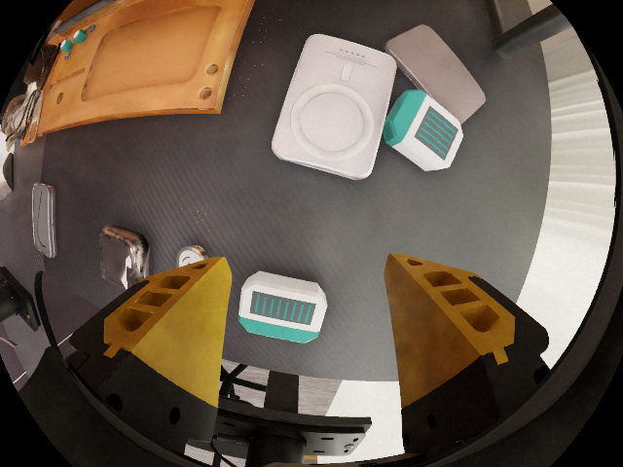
depth of the white magnetic power bank at (x=312, y=120)
Report lengths in mm. Format: JSON
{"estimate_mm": 133}
Is the grey rectangular case at (x=52, y=244) less than 64 mm from the camera? Format: JSON
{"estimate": false}
When you look at this photo, can you tell me which of the two, the white teal block at (x=416, y=125) or the spot at pixel (x=199, y=340), is positioned farther away from the camera that took it? Format: JSON
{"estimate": "white teal block at (x=416, y=125)"}
Depth of the spot at pixel (x=436, y=80) from the viewer? Report lengths in mm. Format: JSON
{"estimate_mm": 133}
What is the distance between the camera and the spot at pixel (x=223, y=292)? Report lengths in mm. Format: JSON
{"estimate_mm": 91}
the spot at pixel (x=520, y=330) or the spot at pixel (x=436, y=142) nearer to camera
Format: JSON
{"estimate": "spot at pixel (x=520, y=330)"}
